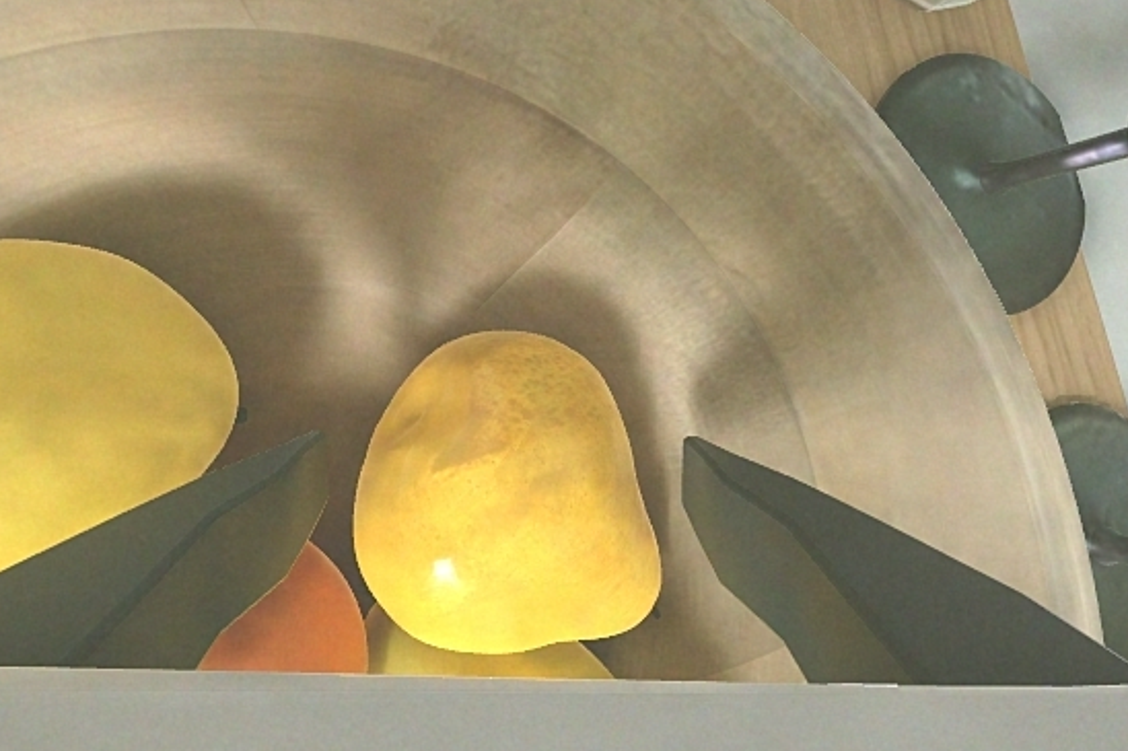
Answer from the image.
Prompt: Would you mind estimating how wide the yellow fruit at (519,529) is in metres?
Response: 0.064

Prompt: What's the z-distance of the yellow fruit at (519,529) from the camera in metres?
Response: 0.122

